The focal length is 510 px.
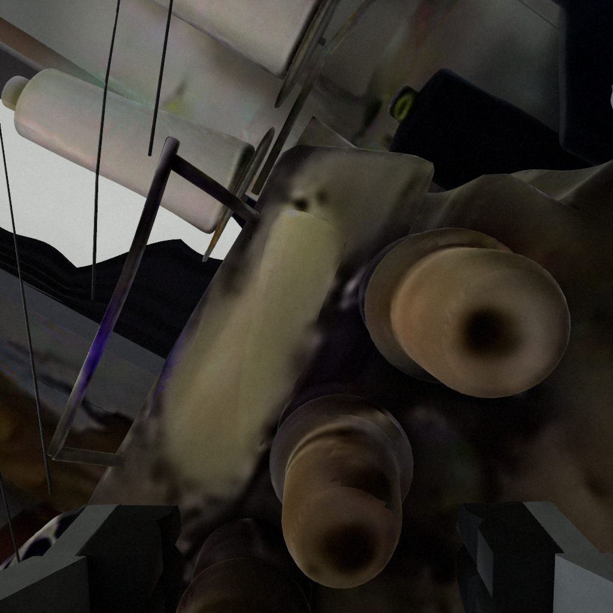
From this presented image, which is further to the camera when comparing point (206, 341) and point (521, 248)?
point (206, 341)

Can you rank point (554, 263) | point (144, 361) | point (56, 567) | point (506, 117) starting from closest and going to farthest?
point (56, 567), point (554, 263), point (506, 117), point (144, 361)

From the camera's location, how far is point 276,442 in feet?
0.324

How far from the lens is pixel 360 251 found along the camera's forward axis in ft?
0.359

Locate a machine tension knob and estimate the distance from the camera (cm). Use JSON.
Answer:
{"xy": [339, 531], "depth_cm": 7.4}

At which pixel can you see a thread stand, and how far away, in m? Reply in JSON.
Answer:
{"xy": [290, 122], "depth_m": 0.441}

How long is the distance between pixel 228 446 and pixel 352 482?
0.053m

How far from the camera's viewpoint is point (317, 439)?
0.290 ft

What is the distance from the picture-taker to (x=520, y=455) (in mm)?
107

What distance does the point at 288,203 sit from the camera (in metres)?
0.117

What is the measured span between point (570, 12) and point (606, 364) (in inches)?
17.65

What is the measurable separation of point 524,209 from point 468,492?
6.0 cm

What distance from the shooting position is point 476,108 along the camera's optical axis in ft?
1.475

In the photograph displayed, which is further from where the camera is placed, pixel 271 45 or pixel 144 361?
pixel 144 361

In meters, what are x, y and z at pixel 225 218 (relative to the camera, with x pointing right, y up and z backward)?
(-0.065, 0.071, -0.412)

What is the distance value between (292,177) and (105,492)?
0.092 metres

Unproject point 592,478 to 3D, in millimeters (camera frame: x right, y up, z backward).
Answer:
(61, -36, -108)

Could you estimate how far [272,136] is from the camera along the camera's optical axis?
451mm

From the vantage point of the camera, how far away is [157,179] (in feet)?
0.332
